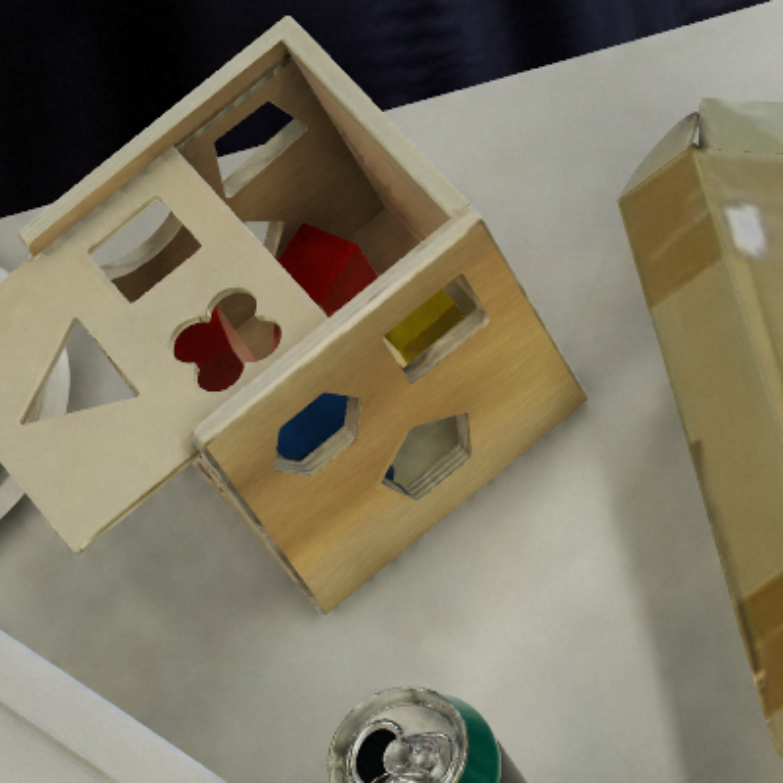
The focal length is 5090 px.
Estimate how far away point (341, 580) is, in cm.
201.8
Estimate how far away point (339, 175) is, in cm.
207.0
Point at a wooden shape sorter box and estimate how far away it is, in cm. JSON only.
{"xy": [341, 488], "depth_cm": 198.0}
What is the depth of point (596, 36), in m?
3.08
